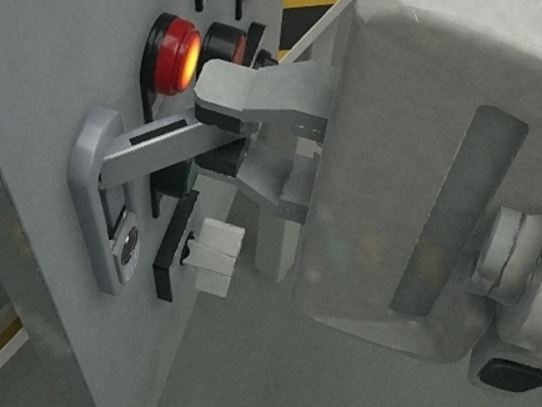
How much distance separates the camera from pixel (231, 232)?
52.4 centimetres

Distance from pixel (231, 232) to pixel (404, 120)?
25.1 centimetres

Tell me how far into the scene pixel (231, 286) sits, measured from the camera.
154.3 centimetres

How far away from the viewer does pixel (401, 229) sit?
33.4 centimetres

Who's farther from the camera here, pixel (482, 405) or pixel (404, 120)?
pixel (482, 405)

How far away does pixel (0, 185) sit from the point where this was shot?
26.7 centimetres

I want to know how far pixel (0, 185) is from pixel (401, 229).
13.7 centimetres

